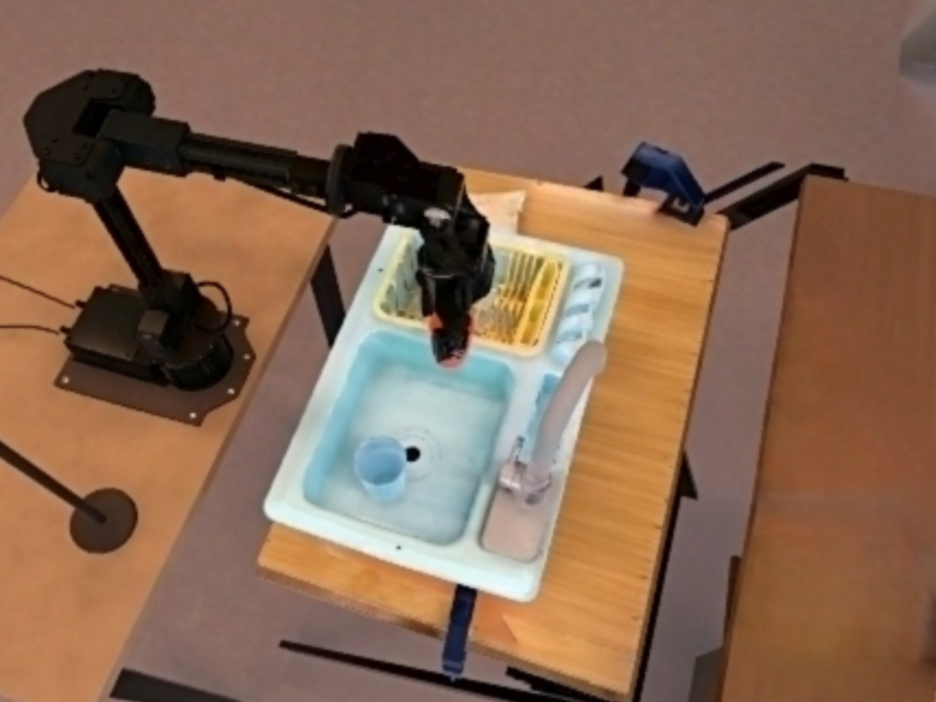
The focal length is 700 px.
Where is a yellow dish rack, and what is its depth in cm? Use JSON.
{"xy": [530, 324], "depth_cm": 76.7}
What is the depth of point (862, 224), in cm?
74.8
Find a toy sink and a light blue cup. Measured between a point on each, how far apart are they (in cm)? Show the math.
Toy sink: at (495, 423), depth ≈ 74.7 cm
Light blue cup: at (375, 455), depth ≈ 70.3 cm
Offset in the image plane ≈ 13.3 cm
Depth offset = 74.7 - 70.3 = 4.4 cm
Total distance = √(offset in the image plane² + depth offset²) = √(13.3² + 4.4²) = 14.0 cm
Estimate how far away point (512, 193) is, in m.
0.89
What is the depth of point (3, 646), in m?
0.74
